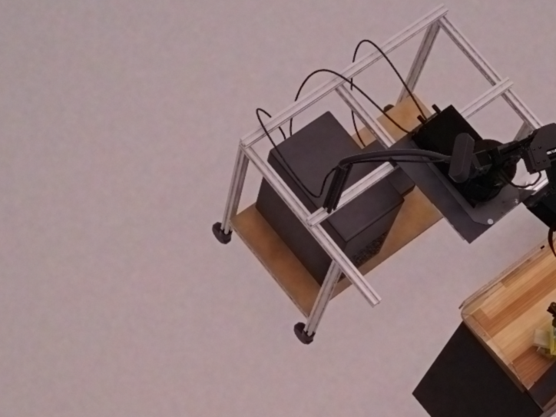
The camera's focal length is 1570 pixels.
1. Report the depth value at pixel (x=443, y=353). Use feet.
10.6 feet.
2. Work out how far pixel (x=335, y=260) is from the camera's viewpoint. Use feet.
10.1 feet.
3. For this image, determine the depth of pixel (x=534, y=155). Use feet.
8.8 feet.
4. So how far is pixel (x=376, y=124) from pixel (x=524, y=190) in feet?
1.1 feet.
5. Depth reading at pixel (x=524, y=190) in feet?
10.2 feet.
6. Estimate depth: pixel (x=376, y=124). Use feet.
10.4 feet.
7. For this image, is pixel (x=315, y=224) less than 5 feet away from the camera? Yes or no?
No.
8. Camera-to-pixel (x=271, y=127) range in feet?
10.2 feet.
